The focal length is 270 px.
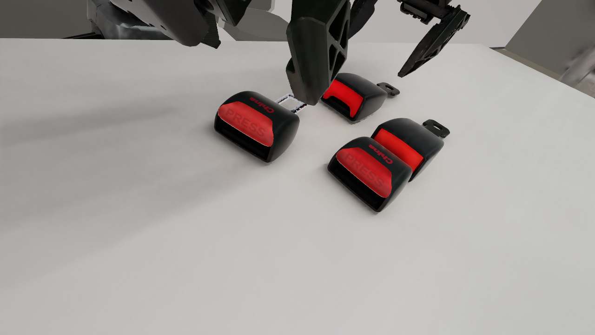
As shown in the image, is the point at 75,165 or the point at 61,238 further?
the point at 75,165

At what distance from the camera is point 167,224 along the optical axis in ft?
0.446

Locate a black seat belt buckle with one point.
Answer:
(349,87)

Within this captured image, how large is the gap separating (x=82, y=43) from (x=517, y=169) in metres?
0.480

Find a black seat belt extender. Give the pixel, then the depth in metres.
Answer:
(267, 139), 0.178 metres

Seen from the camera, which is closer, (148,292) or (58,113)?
(148,292)

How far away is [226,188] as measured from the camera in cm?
16.5

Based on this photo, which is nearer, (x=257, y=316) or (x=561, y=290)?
(x=257, y=316)

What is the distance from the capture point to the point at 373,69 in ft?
1.477

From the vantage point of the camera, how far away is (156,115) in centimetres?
19.5

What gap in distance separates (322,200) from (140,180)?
112 mm

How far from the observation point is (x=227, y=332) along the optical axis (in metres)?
0.110

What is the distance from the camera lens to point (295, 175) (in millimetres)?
194

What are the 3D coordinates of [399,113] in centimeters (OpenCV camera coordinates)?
(13.2, -7.0, 34.2)

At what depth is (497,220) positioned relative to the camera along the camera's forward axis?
0.759 feet

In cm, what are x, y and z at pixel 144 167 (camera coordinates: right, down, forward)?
(-9.0, 0.0, 15.8)

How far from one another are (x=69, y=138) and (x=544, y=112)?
2.776ft

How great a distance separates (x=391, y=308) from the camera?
0.140m

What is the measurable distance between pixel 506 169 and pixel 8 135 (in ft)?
1.452
